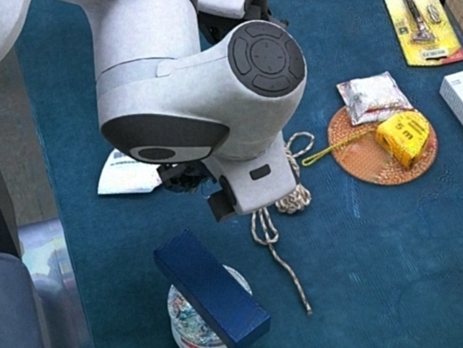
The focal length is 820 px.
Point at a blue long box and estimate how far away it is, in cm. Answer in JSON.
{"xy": [231, 299], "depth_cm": 94.3}
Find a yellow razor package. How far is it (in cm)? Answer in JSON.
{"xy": [424, 35], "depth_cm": 133.9}
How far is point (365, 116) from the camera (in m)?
1.228
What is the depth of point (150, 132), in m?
0.679
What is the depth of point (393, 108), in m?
1.234
